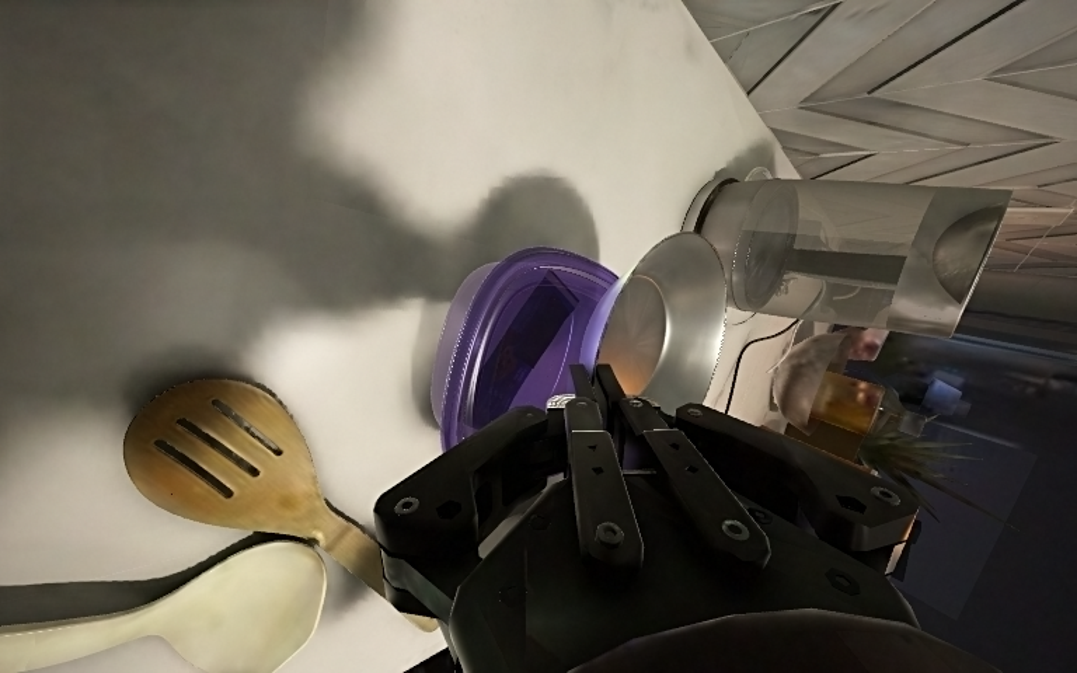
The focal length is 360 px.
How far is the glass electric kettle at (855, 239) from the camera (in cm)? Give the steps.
Physical size ≈ 13.4 cm
Endpoints: (851, 325), (859, 180)
Size in the image = √((859 - 851)² + (325 - 180)²) = 145 px
Distance from the camera = focal length · physical size / size in the image = 360 · 13.4 / 145 = 33.3 cm
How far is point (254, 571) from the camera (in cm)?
21.6
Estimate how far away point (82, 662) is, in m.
0.181
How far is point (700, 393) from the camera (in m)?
0.244
